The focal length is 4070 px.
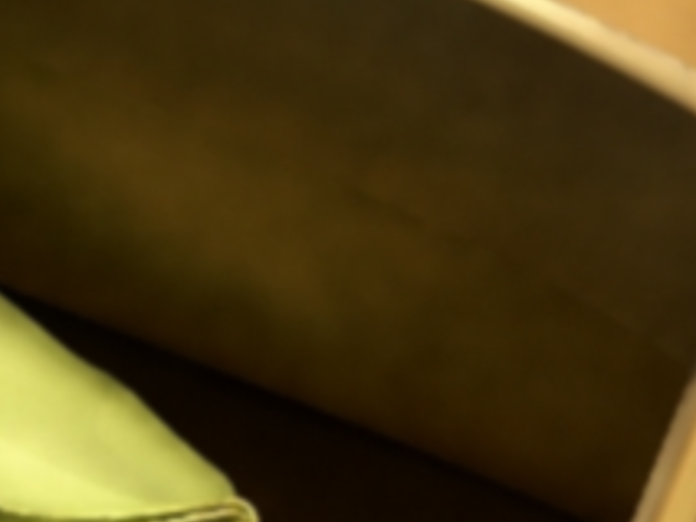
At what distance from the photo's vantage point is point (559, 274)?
3.133 ft

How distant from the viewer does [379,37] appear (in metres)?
0.889

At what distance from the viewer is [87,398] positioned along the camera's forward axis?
1033 mm

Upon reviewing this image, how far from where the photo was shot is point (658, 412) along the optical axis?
1028mm

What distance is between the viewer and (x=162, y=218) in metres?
1.061

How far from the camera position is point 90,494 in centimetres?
96.4

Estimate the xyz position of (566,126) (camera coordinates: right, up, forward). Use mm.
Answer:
(47, 29, 883)

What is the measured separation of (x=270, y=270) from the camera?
3.489 ft

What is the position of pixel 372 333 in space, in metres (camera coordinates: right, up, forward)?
(0.006, -0.019, 1.073)

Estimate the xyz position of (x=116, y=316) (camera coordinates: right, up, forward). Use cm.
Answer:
(-6.5, -1.6, 113.7)

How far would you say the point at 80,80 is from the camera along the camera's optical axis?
1003 millimetres

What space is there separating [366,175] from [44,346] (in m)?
0.125

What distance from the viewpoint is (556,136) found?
0.890m
